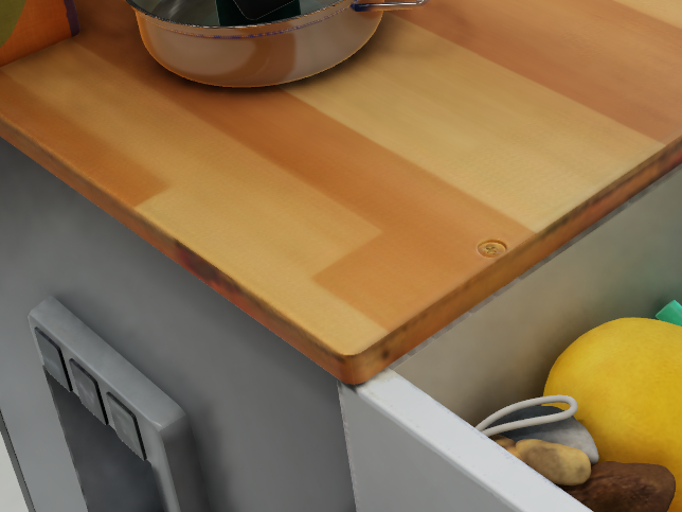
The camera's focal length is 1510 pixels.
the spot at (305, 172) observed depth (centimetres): 49.4
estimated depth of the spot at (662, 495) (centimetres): 42.9
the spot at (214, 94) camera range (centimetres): 53.6
